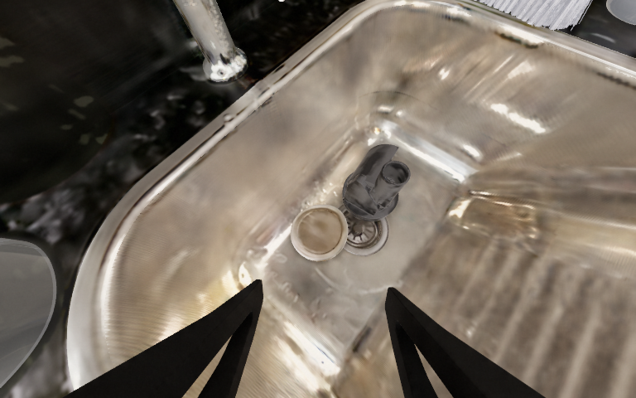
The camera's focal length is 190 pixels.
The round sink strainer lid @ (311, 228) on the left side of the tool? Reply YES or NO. YES
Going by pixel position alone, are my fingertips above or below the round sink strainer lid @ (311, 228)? The fingertips appear below the round sink strainer lid @ (311, 228) in the image.
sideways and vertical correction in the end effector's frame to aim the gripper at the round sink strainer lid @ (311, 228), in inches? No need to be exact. Move the gripper 1 inch left and 3 inches down.
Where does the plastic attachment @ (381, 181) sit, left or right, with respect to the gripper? For the plastic attachment @ (381, 181), it's right.
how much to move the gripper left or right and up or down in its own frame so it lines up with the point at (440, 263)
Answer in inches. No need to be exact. Aligning the claw with the point at (440, 263) in gripper coordinates takes 7 inches right and 4 inches down.
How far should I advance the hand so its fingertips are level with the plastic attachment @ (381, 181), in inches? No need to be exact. The plastic attachment @ (381, 181): 6 inches.
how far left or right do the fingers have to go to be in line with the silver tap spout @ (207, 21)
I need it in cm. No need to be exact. I'd say 9 centimeters left.
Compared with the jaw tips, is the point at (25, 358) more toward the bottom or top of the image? The point at (25, 358) is nearer the bottom of the image than the jaw tips.
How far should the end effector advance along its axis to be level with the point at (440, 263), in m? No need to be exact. Approx. 0.16 meters.
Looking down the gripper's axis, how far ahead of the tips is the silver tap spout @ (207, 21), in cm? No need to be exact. 10 centimeters in the pointing direction.
